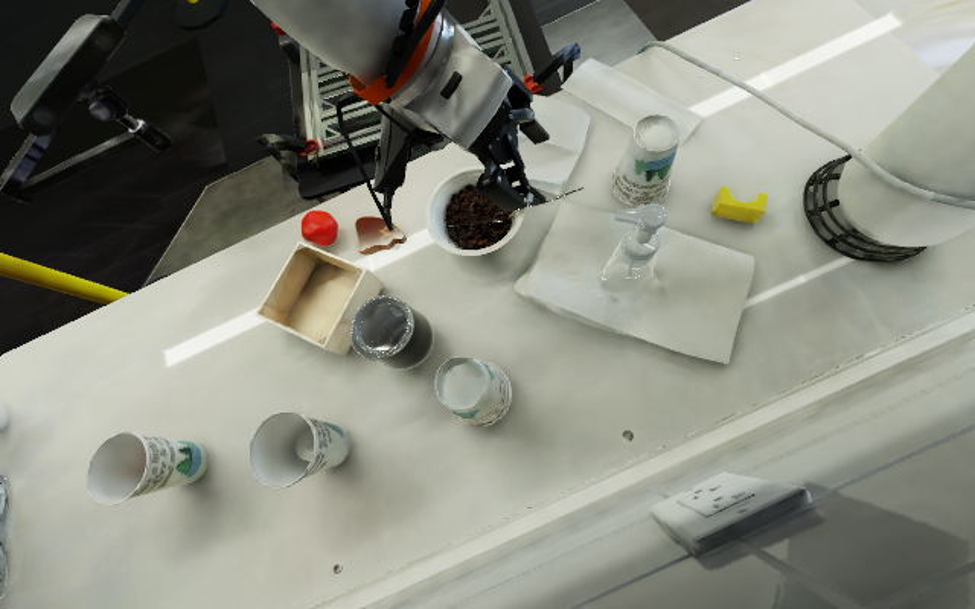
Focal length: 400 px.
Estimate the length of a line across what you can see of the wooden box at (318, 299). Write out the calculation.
Physical span ≈ 13.3 cm
Endpoints: (300, 337), (340, 257)
Apparent span = sqrt((340 - 300)^2 + (337 - 257)^2) = 89 px
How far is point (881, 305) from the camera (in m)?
0.54
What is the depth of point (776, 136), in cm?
63.4
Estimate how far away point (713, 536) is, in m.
0.22
